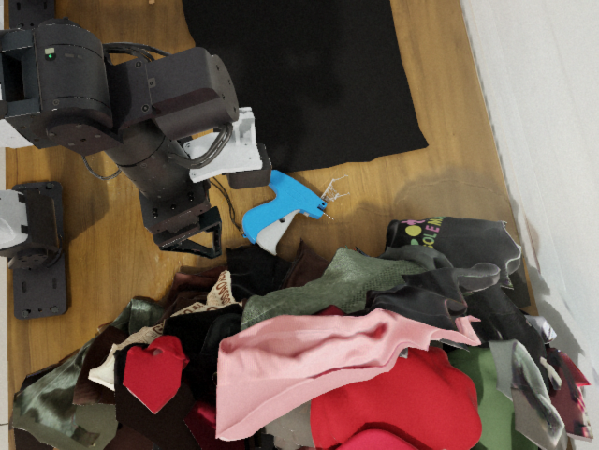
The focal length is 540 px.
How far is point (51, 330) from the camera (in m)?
0.764
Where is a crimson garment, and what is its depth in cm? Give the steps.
Pixel: (154, 372)
Edge pixels: (132, 393), (180, 341)
Apparent size = sqrt((180 - 132)^2 + (393 - 341)^2) = 71 px
Physical size ≈ 7.4 cm
Depth = focal length * physical size / apparent size = 540 * 7.4 / 71 = 56.3 cm
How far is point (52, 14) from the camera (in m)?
0.879
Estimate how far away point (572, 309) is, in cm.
86.4
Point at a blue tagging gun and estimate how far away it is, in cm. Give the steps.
Pixel: (260, 224)
Edge pixels: (267, 251), (307, 188)
Apparent size = sqrt((307 - 267)^2 + (251 - 188)^2) = 75 px
Physical size ≈ 12.1 cm
Depth = focal length * physical size / apparent size = 540 * 12.1 / 75 = 87.1 cm
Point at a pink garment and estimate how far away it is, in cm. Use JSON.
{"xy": [259, 394], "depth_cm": 55.5}
